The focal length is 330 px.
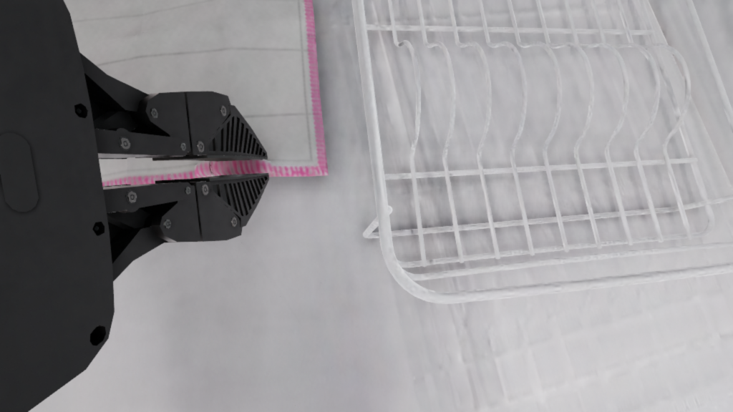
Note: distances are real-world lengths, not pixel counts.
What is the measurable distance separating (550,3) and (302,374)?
1.298 ft

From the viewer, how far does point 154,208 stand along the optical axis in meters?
0.118

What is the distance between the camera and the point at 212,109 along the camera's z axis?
0.475ft

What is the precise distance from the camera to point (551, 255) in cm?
26.7

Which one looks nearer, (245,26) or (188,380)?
(188,380)

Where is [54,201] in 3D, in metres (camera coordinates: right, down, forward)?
(-0.058, -0.001, 0.062)

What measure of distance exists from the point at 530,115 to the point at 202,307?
0.991 ft

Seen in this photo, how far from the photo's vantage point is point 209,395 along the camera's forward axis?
211mm

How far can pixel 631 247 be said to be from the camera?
0.915 feet

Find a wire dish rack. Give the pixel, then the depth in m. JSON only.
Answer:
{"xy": [366, 82], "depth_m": 0.168}

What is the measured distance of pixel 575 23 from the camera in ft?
1.070

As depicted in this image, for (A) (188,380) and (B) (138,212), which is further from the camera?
(A) (188,380)

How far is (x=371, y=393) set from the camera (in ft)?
0.737

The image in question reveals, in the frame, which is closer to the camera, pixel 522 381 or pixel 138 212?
pixel 138 212

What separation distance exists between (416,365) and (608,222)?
200mm

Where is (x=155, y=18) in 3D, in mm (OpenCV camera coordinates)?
(-153, -136, 243)

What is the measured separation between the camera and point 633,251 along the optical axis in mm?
219

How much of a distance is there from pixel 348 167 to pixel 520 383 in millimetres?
202
